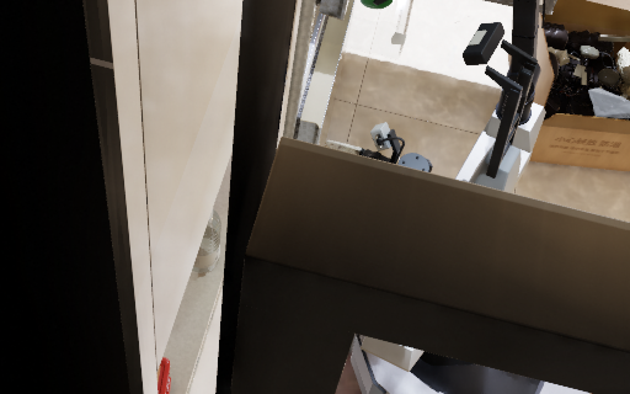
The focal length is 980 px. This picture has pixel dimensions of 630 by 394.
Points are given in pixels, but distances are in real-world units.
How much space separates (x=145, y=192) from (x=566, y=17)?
2.878 meters

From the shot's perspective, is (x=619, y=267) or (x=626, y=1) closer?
(x=619, y=267)

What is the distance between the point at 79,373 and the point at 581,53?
2629 mm

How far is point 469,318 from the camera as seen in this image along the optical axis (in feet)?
2.254

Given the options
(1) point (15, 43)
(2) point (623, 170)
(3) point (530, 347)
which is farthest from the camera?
(2) point (623, 170)

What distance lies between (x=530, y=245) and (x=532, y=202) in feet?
0.125

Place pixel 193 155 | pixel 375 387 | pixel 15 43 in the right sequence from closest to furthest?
pixel 15 43 < pixel 193 155 < pixel 375 387

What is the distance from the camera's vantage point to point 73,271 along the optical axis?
1066 mm

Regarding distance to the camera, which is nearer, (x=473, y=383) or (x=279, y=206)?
(x=279, y=206)

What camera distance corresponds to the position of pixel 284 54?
0.627 meters

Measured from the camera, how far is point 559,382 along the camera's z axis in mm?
736

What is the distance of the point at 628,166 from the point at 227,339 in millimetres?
2968

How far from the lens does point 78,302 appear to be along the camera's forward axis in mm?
1128

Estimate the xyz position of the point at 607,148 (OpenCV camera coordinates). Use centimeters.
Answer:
(99.8, -16.6, 336.1)

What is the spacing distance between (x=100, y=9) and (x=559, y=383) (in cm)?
42.9

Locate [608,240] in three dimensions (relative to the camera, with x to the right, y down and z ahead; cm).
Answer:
(21.6, 3.2, 72.5)

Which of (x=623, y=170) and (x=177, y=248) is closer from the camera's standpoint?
(x=177, y=248)

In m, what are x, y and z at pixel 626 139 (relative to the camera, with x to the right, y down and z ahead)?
(1.051, -0.193, 3.315)

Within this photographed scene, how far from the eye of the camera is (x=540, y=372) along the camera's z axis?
0.730m

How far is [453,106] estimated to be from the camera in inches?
139.78

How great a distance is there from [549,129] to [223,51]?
2.284 m

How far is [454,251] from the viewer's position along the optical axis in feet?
2.314

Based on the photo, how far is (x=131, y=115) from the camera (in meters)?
0.797
